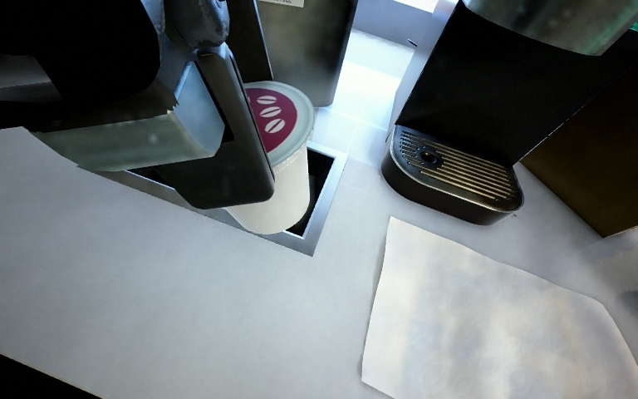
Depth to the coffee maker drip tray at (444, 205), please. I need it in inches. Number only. 12.4
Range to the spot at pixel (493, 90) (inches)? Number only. 11.9
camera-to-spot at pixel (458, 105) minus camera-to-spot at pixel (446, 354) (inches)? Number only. 4.6
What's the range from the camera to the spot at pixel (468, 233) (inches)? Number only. 12.3
